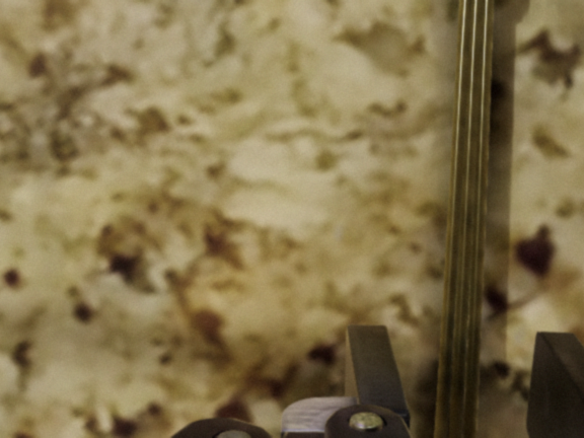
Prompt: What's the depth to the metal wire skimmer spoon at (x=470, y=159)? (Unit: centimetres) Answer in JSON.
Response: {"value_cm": 18.7}

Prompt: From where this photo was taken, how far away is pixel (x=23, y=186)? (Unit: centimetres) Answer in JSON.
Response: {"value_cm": 20.3}

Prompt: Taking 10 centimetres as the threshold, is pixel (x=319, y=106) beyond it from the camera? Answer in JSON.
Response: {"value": true}

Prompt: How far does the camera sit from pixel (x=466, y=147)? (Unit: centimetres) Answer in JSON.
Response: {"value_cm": 18.8}

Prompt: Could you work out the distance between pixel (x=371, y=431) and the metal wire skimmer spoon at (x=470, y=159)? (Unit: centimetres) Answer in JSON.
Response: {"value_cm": 8.2}

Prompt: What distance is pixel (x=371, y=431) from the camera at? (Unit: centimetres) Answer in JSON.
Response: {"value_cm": 12.3}

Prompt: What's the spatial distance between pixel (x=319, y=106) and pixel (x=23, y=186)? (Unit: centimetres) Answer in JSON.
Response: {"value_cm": 6.9}

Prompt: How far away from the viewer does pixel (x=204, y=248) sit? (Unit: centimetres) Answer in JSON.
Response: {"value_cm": 20.2}

